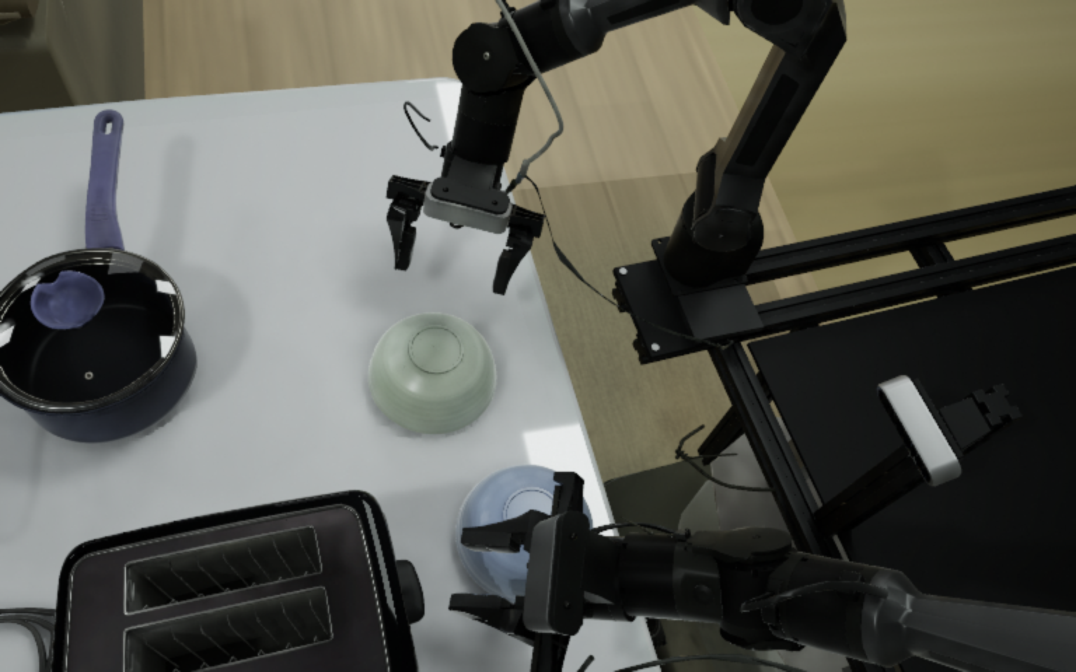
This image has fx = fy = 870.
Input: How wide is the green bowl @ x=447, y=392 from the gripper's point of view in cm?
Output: 12.6
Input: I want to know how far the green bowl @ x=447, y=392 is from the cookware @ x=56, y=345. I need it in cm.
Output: 34.1
